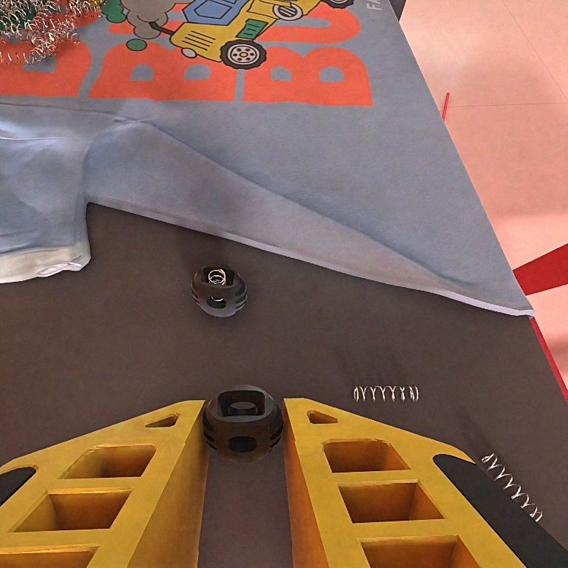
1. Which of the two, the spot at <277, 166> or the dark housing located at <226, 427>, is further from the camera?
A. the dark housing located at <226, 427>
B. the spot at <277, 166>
B
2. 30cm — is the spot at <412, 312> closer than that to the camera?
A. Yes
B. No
A
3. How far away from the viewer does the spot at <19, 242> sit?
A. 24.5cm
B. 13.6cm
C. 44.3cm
B
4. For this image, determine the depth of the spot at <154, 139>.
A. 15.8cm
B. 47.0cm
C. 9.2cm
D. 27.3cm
A
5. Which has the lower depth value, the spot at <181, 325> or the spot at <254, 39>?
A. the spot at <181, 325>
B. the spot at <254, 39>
A
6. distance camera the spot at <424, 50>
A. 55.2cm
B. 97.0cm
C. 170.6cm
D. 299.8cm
B
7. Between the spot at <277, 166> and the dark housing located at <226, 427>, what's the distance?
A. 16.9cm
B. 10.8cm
B
